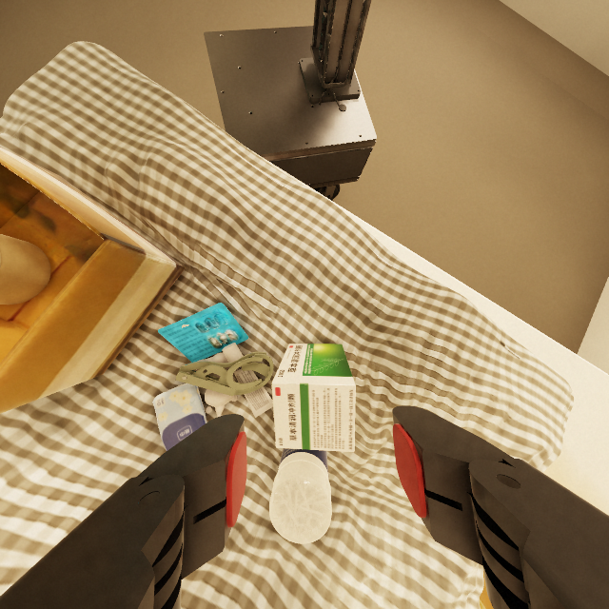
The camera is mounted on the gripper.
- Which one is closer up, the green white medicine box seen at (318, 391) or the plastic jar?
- That would be the green white medicine box.
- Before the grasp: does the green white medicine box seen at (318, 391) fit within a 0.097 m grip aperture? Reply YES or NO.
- YES.
